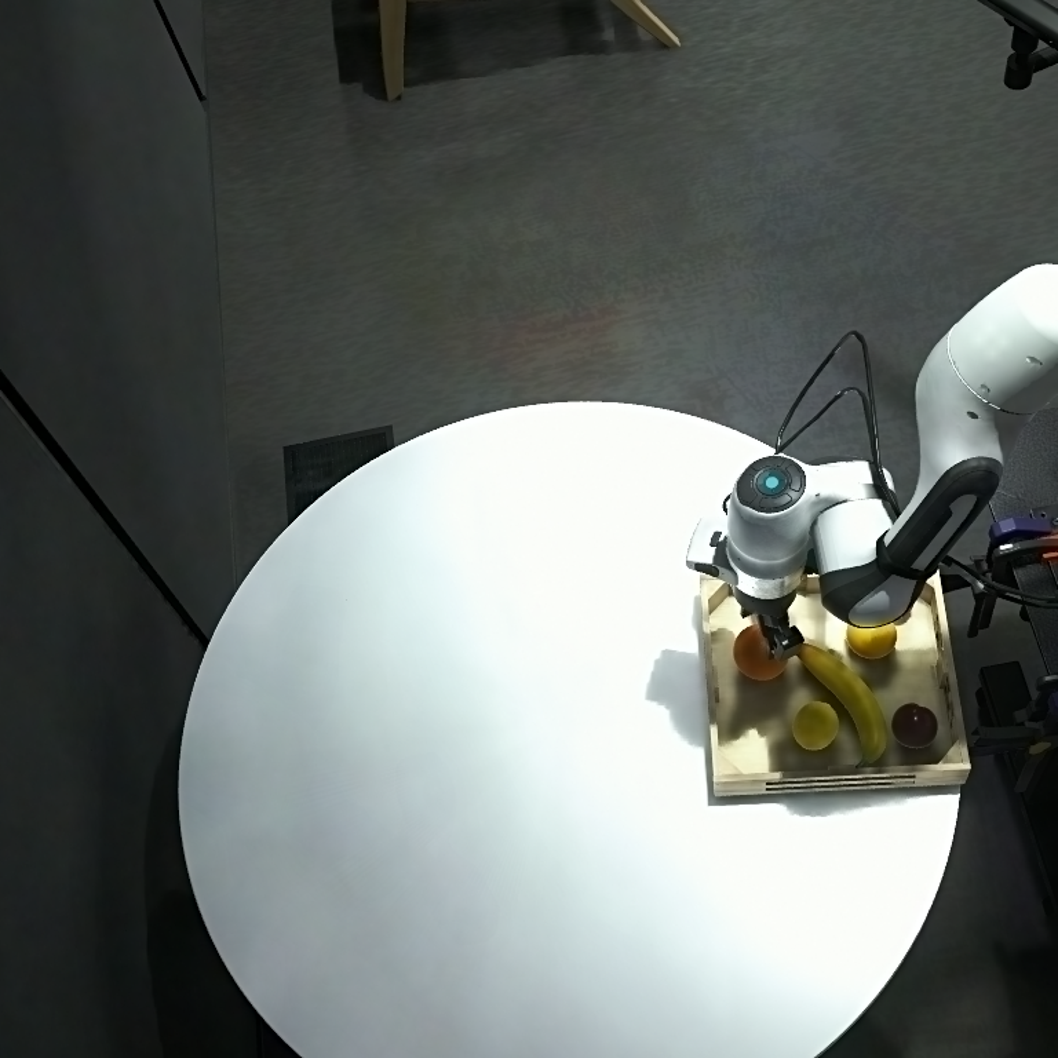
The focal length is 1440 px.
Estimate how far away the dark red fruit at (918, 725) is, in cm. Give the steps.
True size ≈ 5.4 cm
Endpoints: (891, 725), (938, 725)
Apparent size = 938 − 891 = 47 px
Depth = focal length × true size ÷ apparent size = 1440 × 5.4 ÷ 47 = 165.4 cm
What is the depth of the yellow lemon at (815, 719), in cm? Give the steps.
True size ≈ 5.7 cm
Endpoints: (815, 701), (815, 749)
Apparent size = 749 − 701 = 48 px
Depth = focal length × true size ÷ apparent size = 1440 × 5.7 ÷ 48 = 171.0 cm
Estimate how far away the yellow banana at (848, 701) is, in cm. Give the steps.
True size ≈ 15.4 cm
Endpoints: (821, 649), (878, 757)
Apparent size = √((878 − 821)² + (757 − 649)²) = 122 px
Depth = focal length × true size ÷ apparent size = 1440 × 15.4 ÷ 122 = 181.8 cm
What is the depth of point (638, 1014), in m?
1.657
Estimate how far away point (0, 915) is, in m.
1.596
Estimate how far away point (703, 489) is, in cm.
198.6
